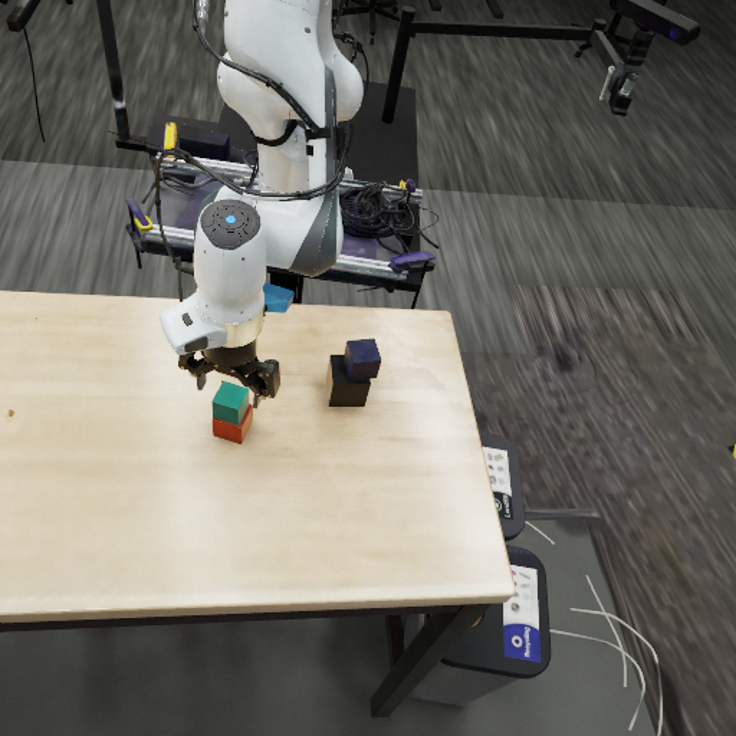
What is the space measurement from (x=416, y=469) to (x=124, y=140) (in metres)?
1.113

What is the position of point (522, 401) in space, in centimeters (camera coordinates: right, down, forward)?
(61.5, 13.4, 249.7)

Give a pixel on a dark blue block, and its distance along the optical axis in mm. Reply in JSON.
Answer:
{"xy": [355, 362], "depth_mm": 1037}

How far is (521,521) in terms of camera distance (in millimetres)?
1568

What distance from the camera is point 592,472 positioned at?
2336mm

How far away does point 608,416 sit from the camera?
2519 mm

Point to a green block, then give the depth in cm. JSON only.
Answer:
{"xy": [224, 400], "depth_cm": 97.6}

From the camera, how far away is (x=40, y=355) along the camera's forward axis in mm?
1089

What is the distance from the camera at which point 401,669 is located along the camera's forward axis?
1.398 m

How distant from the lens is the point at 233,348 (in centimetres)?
83.8

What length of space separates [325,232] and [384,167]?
92.1cm

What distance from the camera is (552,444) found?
7.832ft

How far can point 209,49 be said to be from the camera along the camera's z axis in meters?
0.747

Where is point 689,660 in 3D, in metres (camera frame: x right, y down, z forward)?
(0.997, 0.908, 1.948)

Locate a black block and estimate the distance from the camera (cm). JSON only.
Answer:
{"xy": [350, 396], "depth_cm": 109.7}

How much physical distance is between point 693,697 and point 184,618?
5.507 ft

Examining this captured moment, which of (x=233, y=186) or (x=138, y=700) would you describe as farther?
(x=138, y=700)

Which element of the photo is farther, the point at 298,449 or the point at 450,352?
the point at 450,352

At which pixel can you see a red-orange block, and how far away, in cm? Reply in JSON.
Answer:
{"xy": [229, 431], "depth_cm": 102.0}

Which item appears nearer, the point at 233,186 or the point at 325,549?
the point at 233,186

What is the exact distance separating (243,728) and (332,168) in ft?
4.955
